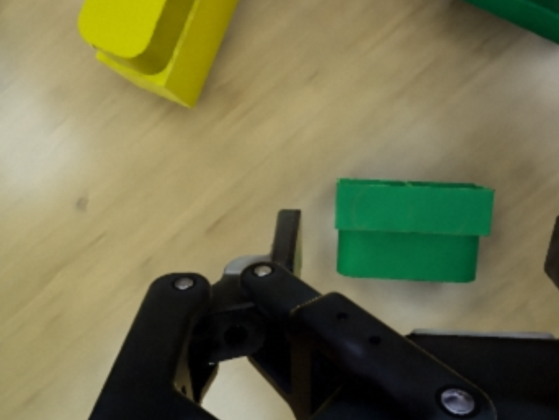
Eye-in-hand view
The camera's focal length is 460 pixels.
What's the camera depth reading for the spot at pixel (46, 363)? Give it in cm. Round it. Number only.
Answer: 24
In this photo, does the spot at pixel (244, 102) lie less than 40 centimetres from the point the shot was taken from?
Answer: Yep.
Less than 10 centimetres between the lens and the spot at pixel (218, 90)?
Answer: Nope.
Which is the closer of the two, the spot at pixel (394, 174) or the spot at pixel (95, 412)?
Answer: spot at pixel (95, 412)
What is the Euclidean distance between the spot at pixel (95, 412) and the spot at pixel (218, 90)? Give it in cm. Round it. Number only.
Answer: 18
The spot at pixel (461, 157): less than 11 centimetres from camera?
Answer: Nope.
